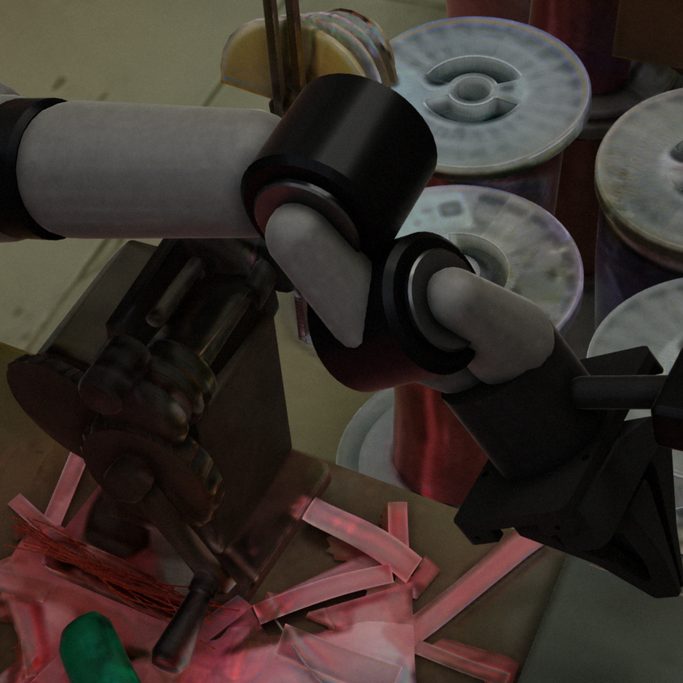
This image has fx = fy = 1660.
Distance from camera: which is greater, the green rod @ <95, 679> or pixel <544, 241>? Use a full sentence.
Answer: For the green rod @ <95, 679> versus pixel <544, 241>, the deeper object is pixel <544, 241>.
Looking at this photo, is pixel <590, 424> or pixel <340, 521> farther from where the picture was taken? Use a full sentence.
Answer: Comparing pixel <590, 424> with pixel <340, 521>, the object at greater depth is pixel <340, 521>.
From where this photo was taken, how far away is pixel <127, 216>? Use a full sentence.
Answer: Along the camera's viewing axis, pixel <127, 216> is 70cm out.
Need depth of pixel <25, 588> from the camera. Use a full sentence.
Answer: The scene depth at pixel <25, 588> is 87cm.
